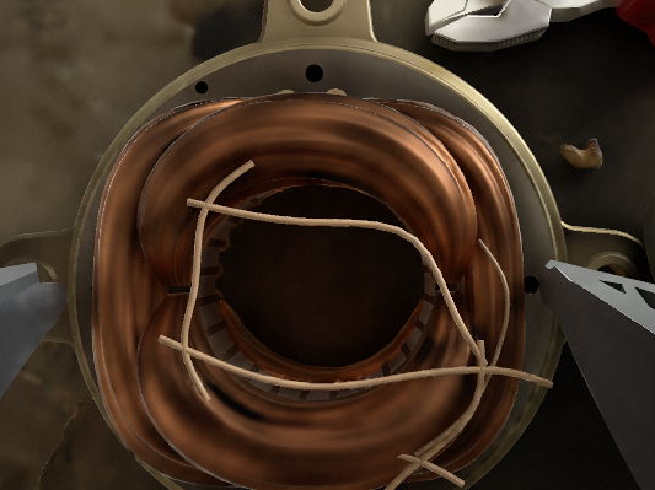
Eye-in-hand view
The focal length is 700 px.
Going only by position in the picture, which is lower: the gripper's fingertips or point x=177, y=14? the gripper's fingertips
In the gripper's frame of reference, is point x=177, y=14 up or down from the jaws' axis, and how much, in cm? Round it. up 4 centimeters
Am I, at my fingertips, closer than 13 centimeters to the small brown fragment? yep
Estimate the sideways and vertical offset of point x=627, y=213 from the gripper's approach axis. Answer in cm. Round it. right 8 centimeters, down 1 centimeter
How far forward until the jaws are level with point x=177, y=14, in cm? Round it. 8 centimeters
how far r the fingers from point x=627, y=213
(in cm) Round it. 10 centimeters
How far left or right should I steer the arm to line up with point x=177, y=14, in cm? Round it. left 4 centimeters
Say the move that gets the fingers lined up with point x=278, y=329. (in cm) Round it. left 1 centimeter; down 4 centimeters
